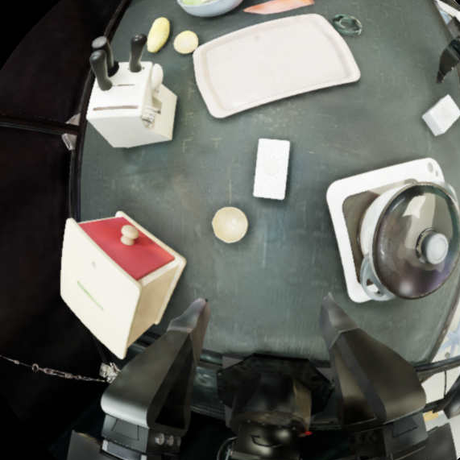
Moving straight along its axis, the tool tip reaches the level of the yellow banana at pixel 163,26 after 0.305 m.
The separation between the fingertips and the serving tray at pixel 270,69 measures 0.290 m.
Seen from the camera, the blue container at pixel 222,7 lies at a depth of 0.190 m.
